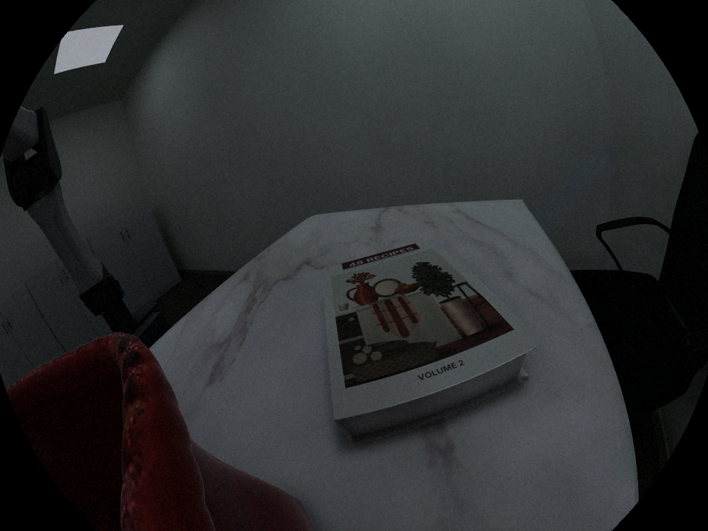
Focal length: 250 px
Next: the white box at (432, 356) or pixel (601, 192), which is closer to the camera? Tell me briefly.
The white box at (432, 356) is closer to the camera.

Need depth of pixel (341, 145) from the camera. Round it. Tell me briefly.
Roughly 1.37m from the viewpoint.

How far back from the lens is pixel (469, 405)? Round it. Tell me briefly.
Around 0.16m.

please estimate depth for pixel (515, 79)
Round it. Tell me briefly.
Depth: 0.81m.

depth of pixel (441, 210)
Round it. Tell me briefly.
Roughly 0.56m.

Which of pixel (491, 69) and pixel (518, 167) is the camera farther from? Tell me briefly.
Pixel (518, 167), it's more distant.

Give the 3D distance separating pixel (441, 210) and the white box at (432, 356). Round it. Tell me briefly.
About 0.46m.

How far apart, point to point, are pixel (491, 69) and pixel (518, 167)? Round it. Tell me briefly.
Looks like 0.52m.

